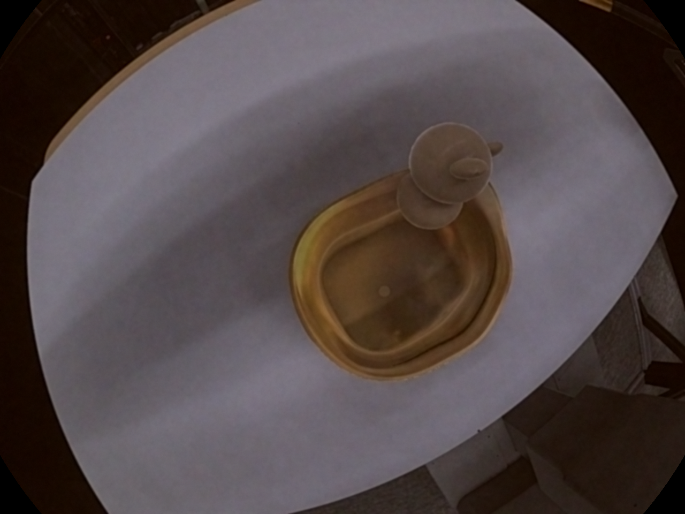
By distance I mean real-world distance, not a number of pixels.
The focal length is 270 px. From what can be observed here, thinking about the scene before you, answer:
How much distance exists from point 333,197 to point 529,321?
154 millimetres

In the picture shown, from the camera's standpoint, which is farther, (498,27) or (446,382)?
(498,27)

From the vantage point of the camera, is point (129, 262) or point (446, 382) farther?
point (129, 262)

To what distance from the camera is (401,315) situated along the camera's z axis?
0.15 metres

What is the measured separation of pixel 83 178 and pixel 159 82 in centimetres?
13.8

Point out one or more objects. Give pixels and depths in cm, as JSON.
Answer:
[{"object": "yellow holder", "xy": [442, 259], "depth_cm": 15.6}]

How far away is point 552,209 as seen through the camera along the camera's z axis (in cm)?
16.0

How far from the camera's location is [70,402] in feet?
0.50

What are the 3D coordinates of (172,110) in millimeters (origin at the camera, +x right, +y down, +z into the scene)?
(-164, -141, 200)

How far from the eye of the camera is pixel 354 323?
0.495 feet

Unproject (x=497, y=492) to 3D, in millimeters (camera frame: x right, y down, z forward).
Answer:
(325, 493, 350)

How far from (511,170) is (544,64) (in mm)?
181

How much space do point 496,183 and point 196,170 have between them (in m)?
0.22

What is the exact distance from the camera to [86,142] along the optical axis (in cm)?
21.0

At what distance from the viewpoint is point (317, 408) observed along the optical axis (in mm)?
147

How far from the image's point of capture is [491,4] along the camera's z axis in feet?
0.71

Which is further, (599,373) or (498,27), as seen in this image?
(599,373)

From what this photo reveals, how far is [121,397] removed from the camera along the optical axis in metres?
0.15
